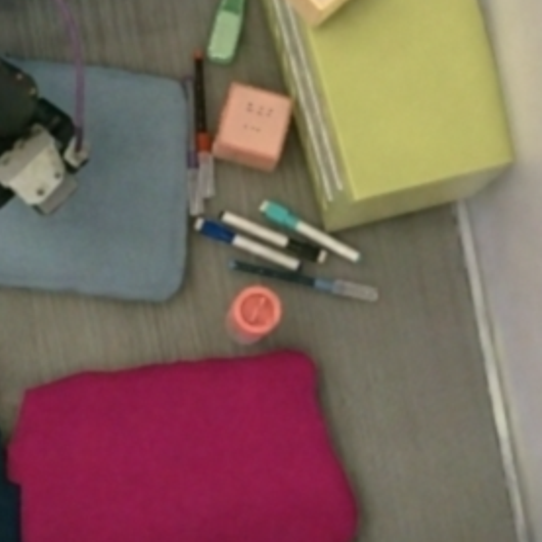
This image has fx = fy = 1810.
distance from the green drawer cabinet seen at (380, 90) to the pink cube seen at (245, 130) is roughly 0.16 m
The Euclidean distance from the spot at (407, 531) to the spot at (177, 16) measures 0.55 m.
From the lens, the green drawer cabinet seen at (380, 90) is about 1.61 m away.
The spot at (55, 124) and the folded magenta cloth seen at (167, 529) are 0.39 m apart.
